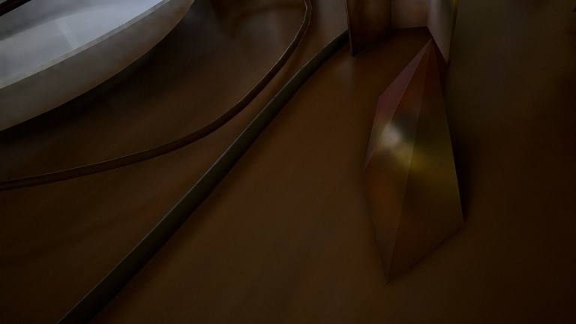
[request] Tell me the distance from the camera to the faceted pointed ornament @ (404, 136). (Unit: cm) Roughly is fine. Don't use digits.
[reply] eight centimetres
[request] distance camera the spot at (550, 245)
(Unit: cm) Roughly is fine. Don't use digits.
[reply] seven centimetres
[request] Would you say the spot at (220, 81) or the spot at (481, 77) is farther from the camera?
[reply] the spot at (220, 81)
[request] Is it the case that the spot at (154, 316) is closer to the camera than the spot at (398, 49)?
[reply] yes
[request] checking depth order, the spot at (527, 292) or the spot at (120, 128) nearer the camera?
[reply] the spot at (527, 292)
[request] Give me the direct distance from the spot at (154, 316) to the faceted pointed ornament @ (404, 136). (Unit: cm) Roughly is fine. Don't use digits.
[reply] seven centimetres
